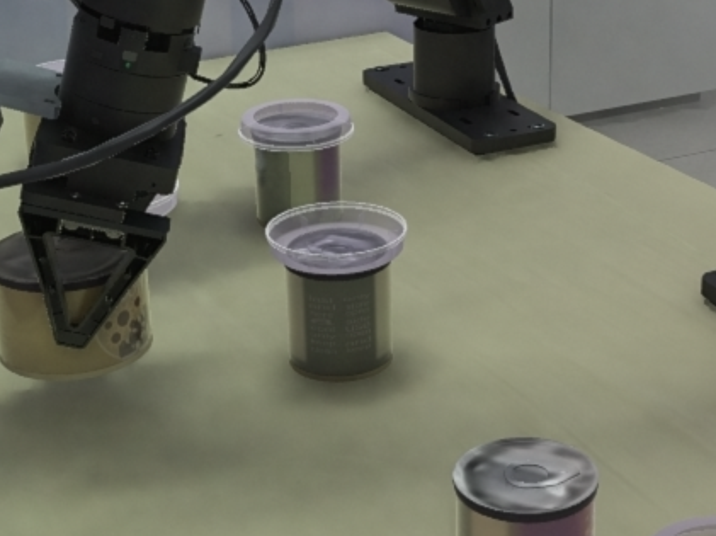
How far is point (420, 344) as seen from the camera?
0.897 meters

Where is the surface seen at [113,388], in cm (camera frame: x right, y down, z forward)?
(-12.6, 6.2, 86.2)

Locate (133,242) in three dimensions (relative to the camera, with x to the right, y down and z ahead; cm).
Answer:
(-10.2, -1.2, 76.2)

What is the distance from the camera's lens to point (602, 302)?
0.939 meters

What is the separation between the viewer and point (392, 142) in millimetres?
1200

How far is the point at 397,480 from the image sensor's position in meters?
0.769

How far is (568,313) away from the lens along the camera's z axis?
92.6 centimetres

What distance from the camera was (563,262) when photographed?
991 millimetres

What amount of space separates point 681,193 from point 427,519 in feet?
1.409

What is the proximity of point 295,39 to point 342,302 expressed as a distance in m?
0.635

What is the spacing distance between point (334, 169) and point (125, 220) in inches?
12.06

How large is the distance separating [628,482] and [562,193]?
36.8cm

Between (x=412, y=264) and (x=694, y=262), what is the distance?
0.559ft

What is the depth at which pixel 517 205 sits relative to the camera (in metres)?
1.080

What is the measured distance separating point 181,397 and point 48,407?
0.217 ft

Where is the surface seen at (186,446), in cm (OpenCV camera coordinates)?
(-8.2, 8.5, 80.5)

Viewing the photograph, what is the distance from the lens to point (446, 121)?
3.924ft

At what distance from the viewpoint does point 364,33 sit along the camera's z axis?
4.810ft
